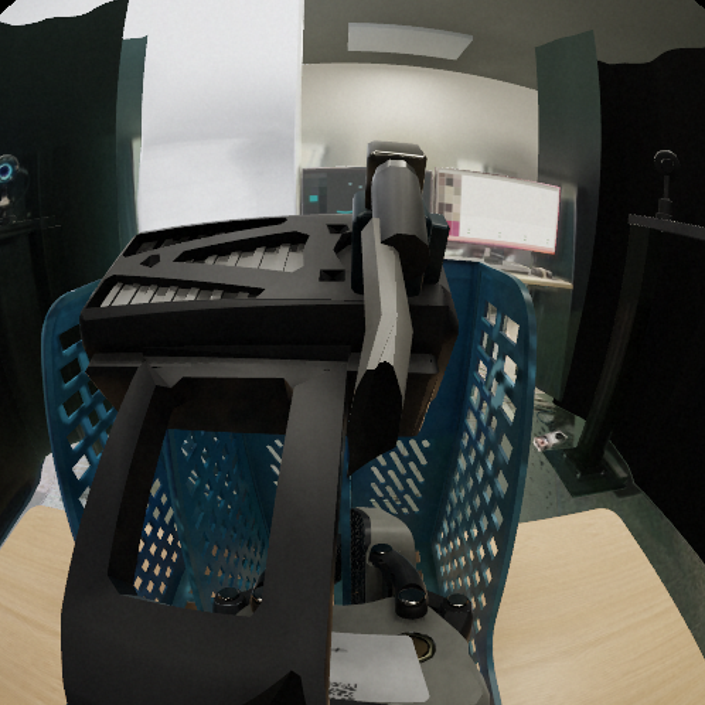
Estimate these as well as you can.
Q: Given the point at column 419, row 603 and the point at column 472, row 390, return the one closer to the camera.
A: the point at column 419, row 603
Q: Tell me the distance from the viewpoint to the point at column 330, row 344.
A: 0.051 m
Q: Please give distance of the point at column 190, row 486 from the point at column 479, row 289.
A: 0.288 m
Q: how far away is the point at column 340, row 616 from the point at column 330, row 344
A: 0.083 m
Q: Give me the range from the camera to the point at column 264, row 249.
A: 0.062 m
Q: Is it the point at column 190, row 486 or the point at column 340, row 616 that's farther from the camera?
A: the point at column 190, row 486
